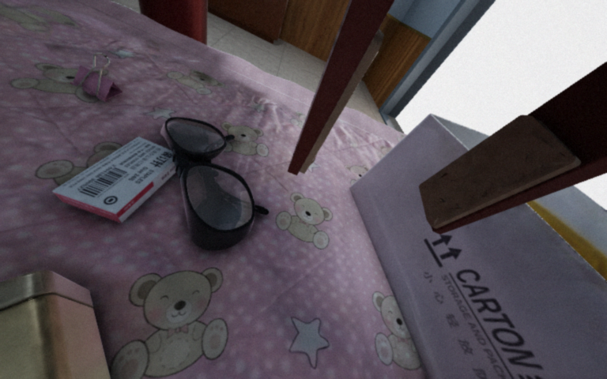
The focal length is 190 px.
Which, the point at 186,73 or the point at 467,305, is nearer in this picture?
the point at 467,305

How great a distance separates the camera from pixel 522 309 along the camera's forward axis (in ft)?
0.355

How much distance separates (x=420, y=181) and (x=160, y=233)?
0.219m

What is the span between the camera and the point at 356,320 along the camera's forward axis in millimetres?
157

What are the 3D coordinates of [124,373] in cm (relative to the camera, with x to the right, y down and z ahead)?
(-9.2, 9.5, 9.6)

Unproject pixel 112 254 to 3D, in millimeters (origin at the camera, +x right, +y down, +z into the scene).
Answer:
(-122, 42, 120)

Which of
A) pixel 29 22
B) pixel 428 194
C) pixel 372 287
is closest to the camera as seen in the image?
pixel 428 194

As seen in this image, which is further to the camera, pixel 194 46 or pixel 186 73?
pixel 194 46

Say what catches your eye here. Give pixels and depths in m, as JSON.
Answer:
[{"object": "black glasses", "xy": [229, 206], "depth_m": 0.152}, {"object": "pink binder clip", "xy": [86, 76], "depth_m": 0.184}]

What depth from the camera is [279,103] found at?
1.080 feet

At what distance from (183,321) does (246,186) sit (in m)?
0.104

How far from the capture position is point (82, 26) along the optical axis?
0.799ft

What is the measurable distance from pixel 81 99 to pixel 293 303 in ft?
0.901

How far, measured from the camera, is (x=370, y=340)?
15.2cm

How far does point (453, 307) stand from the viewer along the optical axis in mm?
138

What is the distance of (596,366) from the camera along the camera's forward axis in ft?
0.285

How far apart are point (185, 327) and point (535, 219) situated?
0.706 ft

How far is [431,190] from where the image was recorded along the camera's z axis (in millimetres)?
78
